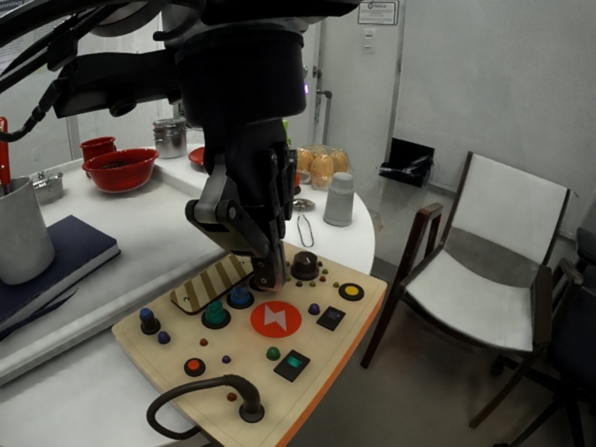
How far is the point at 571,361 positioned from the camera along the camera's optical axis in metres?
0.416

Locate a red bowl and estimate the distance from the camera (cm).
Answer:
(121, 180), 43.2 cm

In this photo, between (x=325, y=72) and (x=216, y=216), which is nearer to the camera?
(x=216, y=216)

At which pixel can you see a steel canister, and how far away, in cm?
(164, 144), 66.0 cm

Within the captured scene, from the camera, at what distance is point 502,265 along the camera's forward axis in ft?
3.350

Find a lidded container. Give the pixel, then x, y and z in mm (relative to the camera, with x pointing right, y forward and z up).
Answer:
(53,188), at (-484, 411, 68)

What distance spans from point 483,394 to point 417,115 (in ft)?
3.904

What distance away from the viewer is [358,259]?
0.335 meters

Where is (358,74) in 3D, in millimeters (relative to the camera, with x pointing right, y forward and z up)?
(288, 1188, 702)

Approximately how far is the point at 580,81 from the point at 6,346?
4.951ft

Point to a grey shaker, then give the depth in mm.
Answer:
[339, 193], 386 mm

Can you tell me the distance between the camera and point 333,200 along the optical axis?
1.293ft

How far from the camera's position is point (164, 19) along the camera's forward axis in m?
0.113

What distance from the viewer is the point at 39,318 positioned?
7.26 inches

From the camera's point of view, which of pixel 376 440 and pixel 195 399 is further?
pixel 376 440

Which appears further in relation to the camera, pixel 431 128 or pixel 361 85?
pixel 361 85

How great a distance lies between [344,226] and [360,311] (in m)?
0.202

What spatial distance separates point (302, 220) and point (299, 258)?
171mm

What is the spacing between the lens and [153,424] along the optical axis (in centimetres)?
10.2

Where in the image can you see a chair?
(532, 215)

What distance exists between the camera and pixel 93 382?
0.506ft

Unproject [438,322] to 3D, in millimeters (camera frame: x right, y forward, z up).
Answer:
(377, 666, -267)

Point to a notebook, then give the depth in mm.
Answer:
(71, 251), 258 mm
